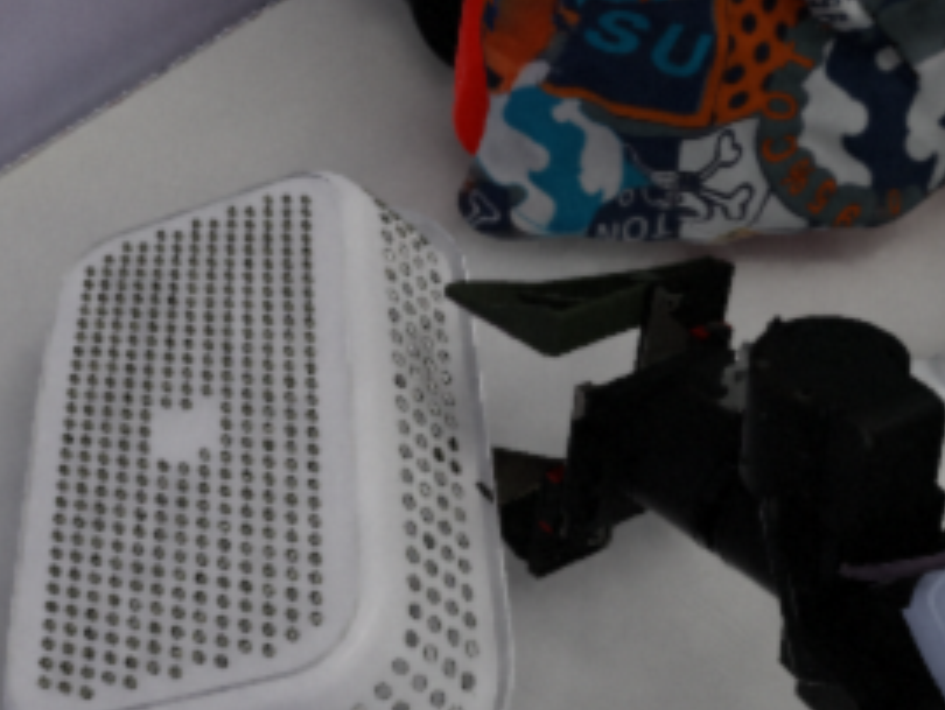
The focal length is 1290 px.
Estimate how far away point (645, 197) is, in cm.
78.7
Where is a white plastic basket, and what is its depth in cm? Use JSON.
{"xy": [201, 348], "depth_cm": 65.5}
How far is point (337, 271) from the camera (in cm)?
64.8
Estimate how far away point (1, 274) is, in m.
0.852
